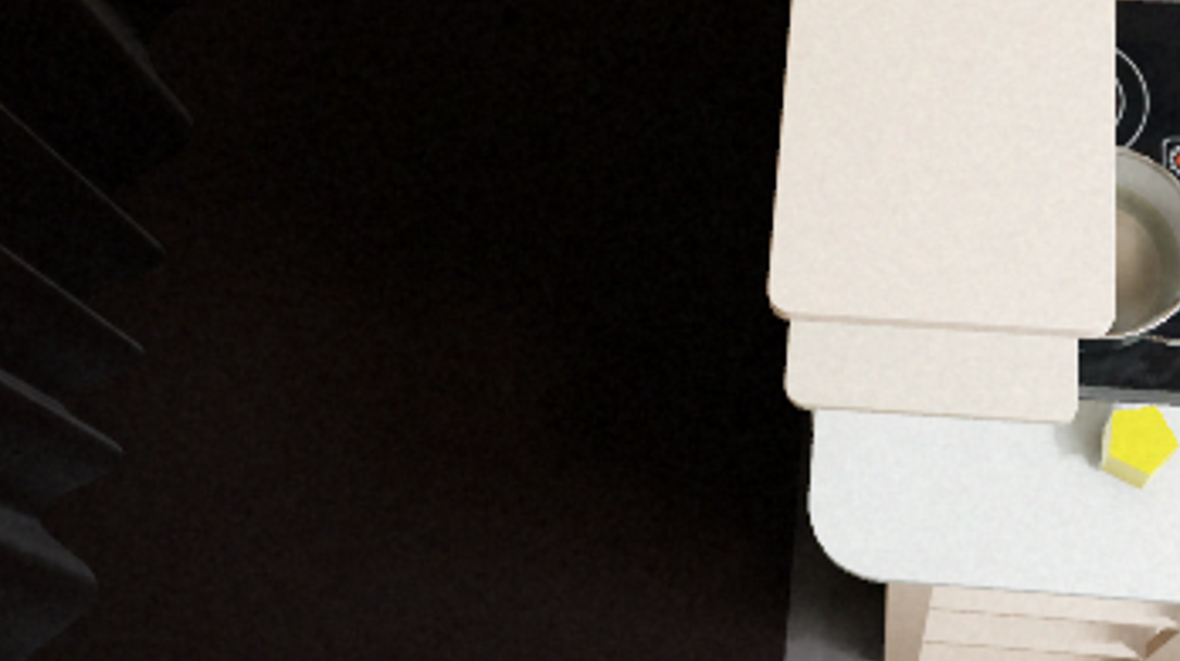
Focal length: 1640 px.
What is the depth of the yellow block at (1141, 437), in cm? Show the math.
Actual size ~ 5.0 cm
Endpoints: (1119, 481), (1157, 406)
Apparent size = sqrt((1157 - 1119)**2 + (481 - 406)**2) = 84 px
Distance = focal length * actual size / apparent size = 1640 * 5.0 / 84 = 97.6 cm
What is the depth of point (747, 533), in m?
1.493
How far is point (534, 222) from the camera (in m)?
1.633
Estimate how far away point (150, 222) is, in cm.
166.3
